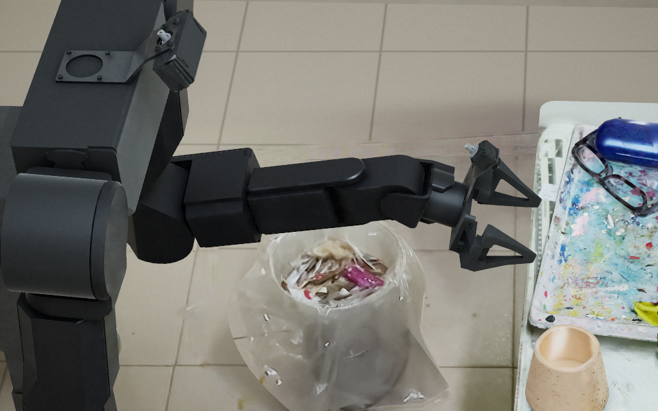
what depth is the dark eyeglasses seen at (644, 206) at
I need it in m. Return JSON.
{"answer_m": 2.73}

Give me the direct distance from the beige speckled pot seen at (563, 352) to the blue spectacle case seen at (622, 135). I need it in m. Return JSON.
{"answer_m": 0.38}

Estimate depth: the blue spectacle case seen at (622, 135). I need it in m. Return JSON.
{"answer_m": 2.78}

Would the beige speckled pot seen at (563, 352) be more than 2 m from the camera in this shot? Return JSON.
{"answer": true}

